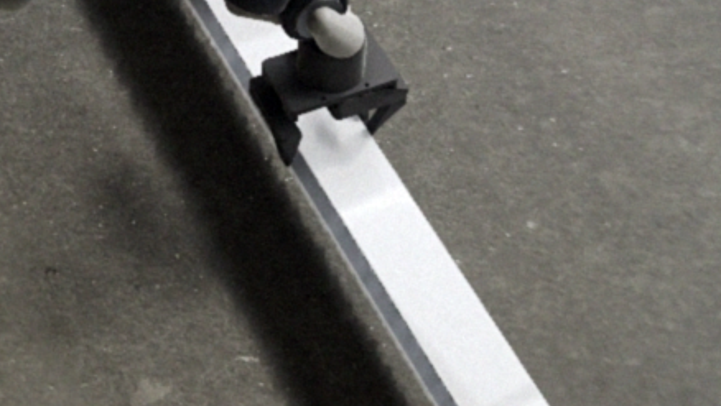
estimated depth of the white bar @ <381, 240> = 1.43 m.
the surface at <440, 290> observed depth = 1.41 m.
the surface at <348, 27> distance from the white bar @ <381, 240> = 0.19 m.
the surface at <348, 27> range from camera = 1.36 m.
the surface at <441, 308> depth value = 1.40 m.
